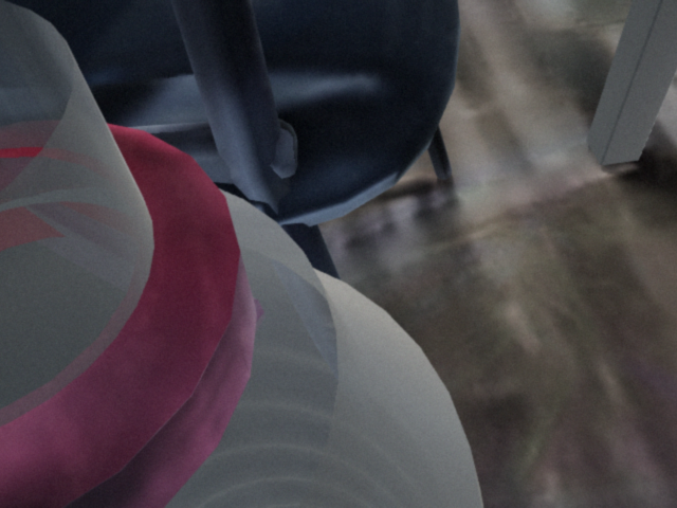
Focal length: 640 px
> Estimate depth: pixel (x=258, y=73).
around 184 mm
> Is distance camera to pixel (x=225, y=123) smaller than 78 mm?
nope
> i need the depth for pixel (x=249, y=196)
around 209 mm
